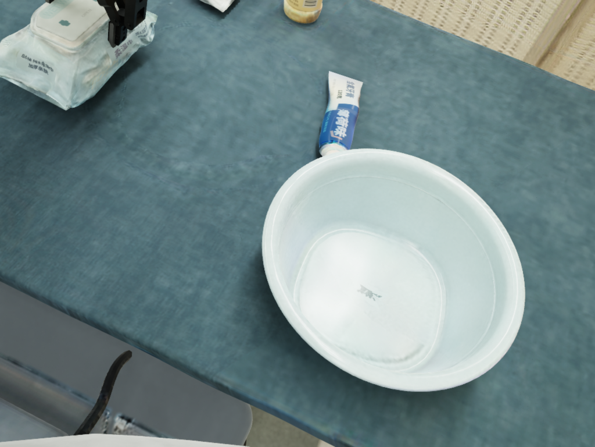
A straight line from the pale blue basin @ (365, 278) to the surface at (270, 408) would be 6.9 in long.
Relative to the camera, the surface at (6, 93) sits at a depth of 24.5 in.
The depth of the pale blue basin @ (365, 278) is 22.1 in.
